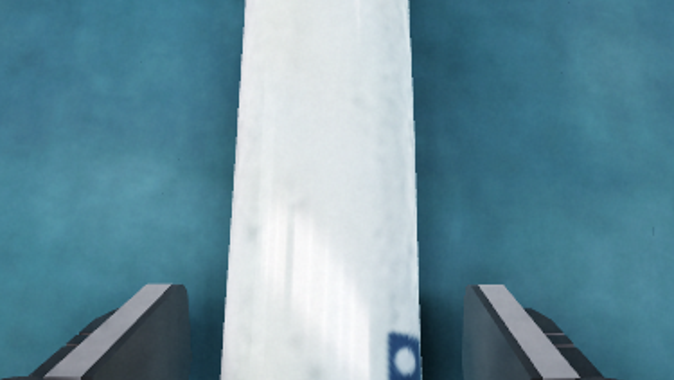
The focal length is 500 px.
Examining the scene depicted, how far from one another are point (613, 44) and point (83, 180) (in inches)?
5.84

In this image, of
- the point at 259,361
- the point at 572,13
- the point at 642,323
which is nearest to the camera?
the point at 259,361

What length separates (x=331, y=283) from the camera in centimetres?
8.5

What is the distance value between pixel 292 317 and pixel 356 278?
13mm

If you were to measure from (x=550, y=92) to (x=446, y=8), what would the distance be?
0.124 ft

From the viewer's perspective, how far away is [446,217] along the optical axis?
0.413 feet

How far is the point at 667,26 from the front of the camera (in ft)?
0.453

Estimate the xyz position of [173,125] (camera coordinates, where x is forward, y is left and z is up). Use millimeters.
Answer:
(135, 44, 17)

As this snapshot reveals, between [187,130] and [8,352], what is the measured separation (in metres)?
0.067

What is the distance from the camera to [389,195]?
0.094m

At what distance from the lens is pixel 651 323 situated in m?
0.117

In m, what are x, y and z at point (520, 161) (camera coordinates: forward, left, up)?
(0.129, -0.048, 0.008)

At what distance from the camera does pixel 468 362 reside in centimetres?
10.0

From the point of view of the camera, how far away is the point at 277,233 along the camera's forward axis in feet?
0.287

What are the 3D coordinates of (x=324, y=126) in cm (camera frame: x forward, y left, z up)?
(9.2, 0.2, 1.2)

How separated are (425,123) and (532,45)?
3.9cm

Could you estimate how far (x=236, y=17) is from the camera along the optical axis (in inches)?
5.62

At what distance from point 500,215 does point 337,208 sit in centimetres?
5.6

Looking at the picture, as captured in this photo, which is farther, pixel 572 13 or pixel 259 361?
pixel 572 13

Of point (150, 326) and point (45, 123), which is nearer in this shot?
point (150, 326)

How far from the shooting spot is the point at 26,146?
13.4 cm

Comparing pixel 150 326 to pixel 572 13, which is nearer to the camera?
pixel 150 326

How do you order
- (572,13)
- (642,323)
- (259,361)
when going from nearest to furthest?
(259,361)
(642,323)
(572,13)
